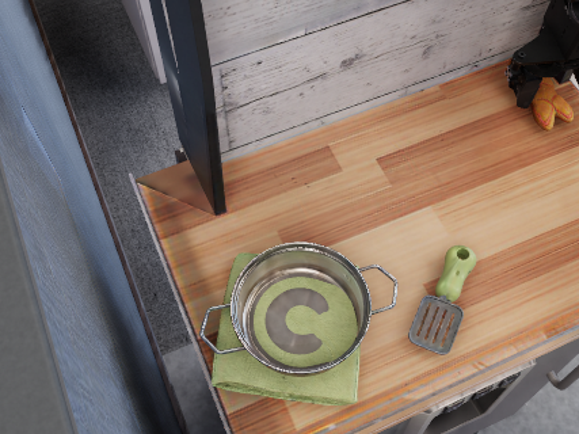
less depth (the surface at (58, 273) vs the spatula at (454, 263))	the surface at (58, 273)
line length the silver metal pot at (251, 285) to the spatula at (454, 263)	15.6 cm
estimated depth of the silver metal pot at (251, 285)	53.0 cm
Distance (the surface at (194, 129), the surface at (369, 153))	16.3 cm
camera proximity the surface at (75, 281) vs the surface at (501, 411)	the surface at (75, 281)
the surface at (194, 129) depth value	52.8 cm
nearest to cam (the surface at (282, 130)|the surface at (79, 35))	the surface at (282, 130)
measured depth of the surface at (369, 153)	60.8 cm
